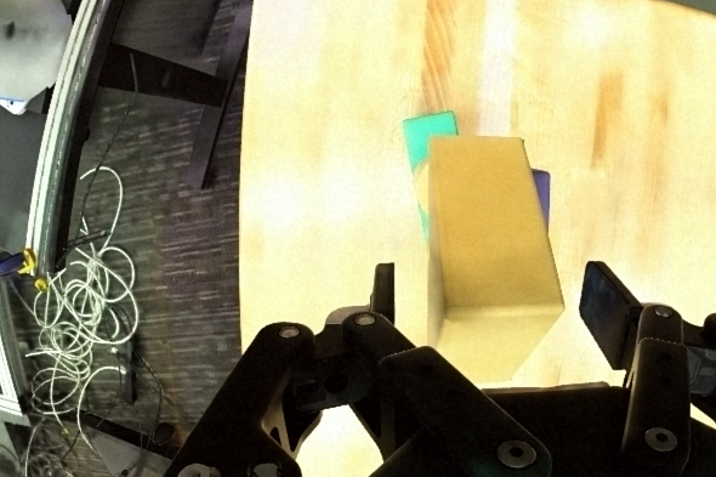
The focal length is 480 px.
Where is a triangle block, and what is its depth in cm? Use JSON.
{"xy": [475, 318], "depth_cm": 13.8}
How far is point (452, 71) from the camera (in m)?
0.390
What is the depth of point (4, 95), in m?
0.413
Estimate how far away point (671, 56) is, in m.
0.386
